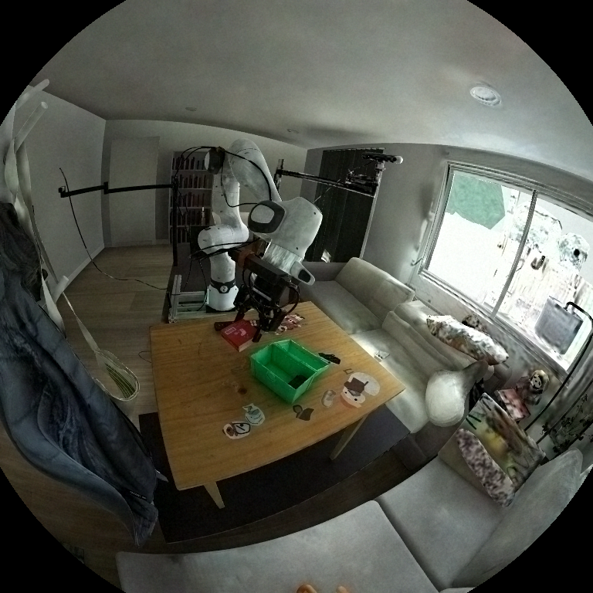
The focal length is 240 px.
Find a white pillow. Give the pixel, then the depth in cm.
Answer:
[440, 402], 99.7 cm

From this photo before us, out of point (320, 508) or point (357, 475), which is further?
point (357, 475)

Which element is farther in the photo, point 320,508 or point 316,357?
point 320,508

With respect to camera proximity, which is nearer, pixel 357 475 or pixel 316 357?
pixel 316 357

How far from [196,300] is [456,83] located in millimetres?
1912

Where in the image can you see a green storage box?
(285,368)

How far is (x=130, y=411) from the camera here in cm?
46.5

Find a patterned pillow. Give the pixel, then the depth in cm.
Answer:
(453, 329), 131.3 cm

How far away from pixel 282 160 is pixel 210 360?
38.13 inches

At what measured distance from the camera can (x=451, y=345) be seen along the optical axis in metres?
1.279

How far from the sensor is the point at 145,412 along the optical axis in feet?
3.921

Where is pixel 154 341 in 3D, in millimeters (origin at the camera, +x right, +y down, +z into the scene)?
(-408, 129, 582)

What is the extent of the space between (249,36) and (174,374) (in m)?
1.731

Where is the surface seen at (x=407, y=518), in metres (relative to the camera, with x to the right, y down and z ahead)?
(0.446, 0.893, 0.569)

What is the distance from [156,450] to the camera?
0.706 metres

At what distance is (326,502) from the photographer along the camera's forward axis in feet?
3.032

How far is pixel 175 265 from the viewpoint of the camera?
1.500 m

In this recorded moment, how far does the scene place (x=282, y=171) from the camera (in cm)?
106.1

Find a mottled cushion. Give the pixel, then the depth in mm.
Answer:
(474, 454), 661 mm

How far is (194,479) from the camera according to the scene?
0.299 meters

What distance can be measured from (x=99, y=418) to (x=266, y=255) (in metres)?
0.506
